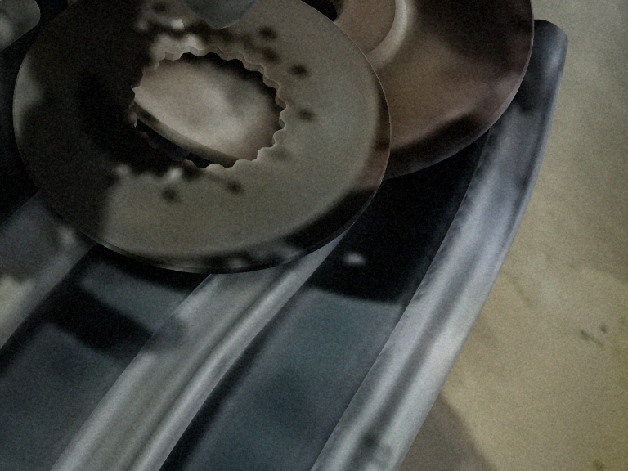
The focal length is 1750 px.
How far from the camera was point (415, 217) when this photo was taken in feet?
1.50

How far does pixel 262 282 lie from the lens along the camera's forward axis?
420 millimetres

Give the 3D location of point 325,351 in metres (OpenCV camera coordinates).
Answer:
(0.003, 0.028, 0.421)

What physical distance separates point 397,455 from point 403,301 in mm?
51

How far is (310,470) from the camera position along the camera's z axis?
1.299ft

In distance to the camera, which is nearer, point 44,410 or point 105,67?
point 44,410

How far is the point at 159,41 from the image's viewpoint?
43.3cm

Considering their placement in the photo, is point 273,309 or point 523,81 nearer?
point 273,309

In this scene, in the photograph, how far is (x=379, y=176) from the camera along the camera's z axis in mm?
419

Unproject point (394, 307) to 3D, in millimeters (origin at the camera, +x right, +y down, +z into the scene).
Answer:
(20, 18, 437)

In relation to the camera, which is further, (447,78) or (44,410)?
(447,78)

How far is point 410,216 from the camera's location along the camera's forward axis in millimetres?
455

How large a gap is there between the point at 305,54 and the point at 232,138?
1.23 inches

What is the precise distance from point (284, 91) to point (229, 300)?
55mm

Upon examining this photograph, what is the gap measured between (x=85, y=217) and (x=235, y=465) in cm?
6.6

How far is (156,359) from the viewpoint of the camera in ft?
1.28

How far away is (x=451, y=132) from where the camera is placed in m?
0.43
